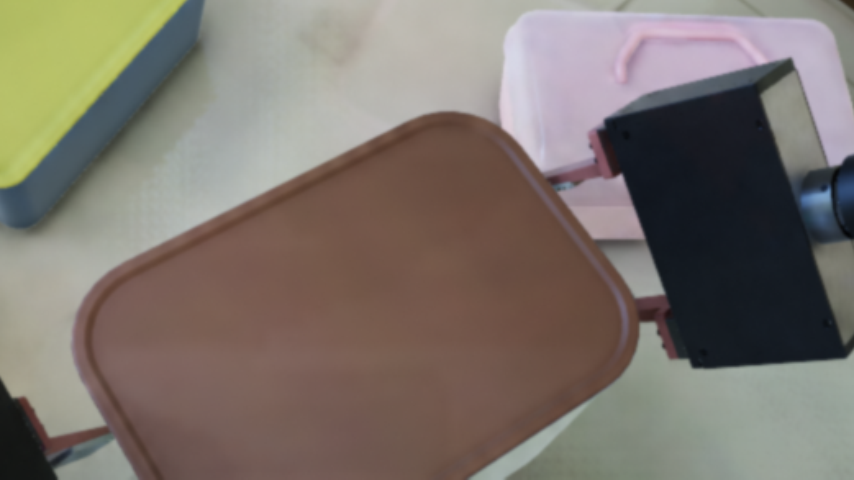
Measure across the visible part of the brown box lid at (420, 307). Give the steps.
True size ≈ 24.9 cm
Edge pixels: (124, 455), (583, 227)
Size in pixels = √((583 - 124)² + (455 - 227)²) = 513 px
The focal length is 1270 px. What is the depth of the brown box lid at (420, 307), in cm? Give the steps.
Depth = focal length · true size / size in pixels = 1270 · 24.9 / 513 = 61.6 cm
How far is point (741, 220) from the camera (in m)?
0.606
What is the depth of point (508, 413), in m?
0.603
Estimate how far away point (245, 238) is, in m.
0.622
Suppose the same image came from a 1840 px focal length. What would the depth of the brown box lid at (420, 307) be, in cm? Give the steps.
Depth = focal length · true size / size in pixels = 1840 · 24.9 / 513 = 89.3 cm
